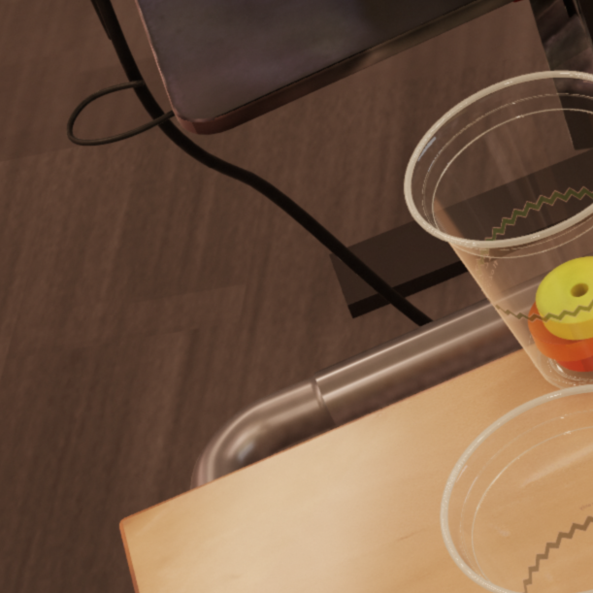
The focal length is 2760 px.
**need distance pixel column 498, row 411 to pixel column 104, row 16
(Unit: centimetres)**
52.0 centimetres.

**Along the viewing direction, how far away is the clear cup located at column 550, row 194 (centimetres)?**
111.4 centimetres.

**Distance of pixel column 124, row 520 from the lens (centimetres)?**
115.1 centimetres.

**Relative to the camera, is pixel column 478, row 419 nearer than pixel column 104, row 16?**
Yes.

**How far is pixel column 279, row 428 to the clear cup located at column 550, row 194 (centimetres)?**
16.9 centimetres.

